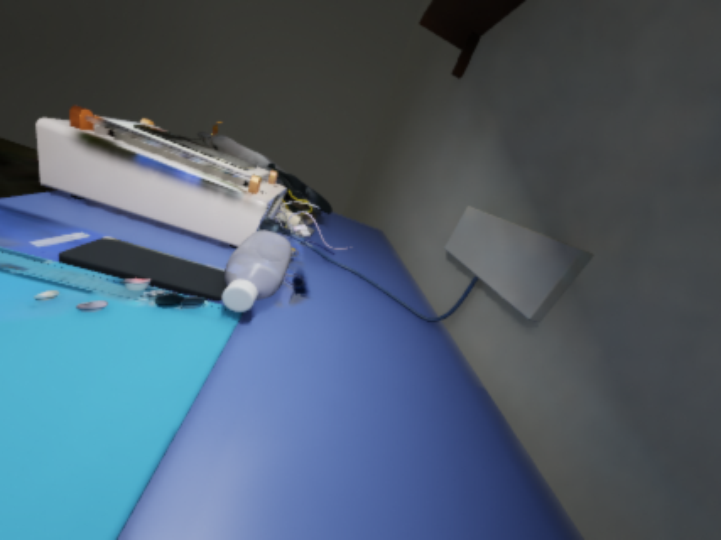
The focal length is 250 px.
The clear plastic bottle at (255, 262) has a depth from the camera of 27 centimeters.
Between the black glove at (308, 193) and the white machine at (179, 172), the one lying at greater depth is the black glove.
Pixel (65, 513) sits 11 centimeters from the camera.
